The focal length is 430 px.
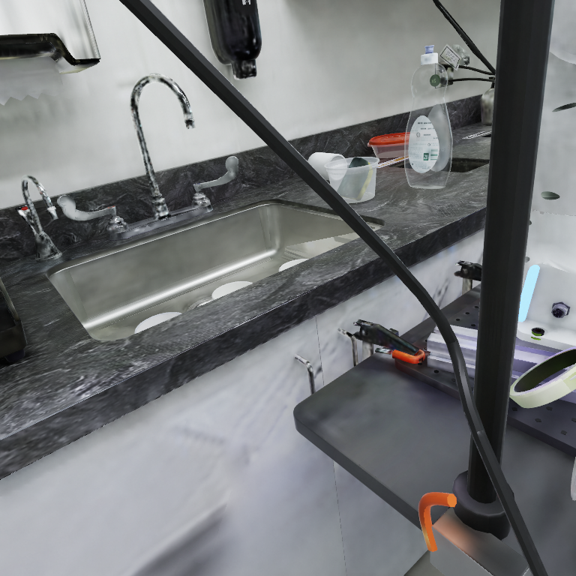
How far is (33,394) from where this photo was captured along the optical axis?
0.442m

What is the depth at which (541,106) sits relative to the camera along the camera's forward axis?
232 mm

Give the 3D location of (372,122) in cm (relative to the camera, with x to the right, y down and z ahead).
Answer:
(26.8, -52.6, 136.8)

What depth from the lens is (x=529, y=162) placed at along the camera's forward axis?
24.2cm

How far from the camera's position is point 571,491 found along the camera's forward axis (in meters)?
0.334

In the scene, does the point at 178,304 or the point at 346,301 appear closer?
the point at 346,301

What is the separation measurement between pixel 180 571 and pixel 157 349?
33.0 centimetres

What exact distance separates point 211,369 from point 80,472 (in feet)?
0.560

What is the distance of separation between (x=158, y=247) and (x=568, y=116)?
74.9cm

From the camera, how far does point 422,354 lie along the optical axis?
0.580 meters

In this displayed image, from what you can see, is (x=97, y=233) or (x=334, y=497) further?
(x=97, y=233)

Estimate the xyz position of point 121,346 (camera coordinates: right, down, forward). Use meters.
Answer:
(-0.196, 0.069, 0.504)

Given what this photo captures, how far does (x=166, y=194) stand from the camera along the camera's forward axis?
1.028 meters

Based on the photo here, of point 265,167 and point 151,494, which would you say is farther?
point 265,167

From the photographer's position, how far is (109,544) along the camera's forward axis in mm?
503

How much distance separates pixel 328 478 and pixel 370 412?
0.903ft

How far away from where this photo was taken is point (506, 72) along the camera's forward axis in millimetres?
226
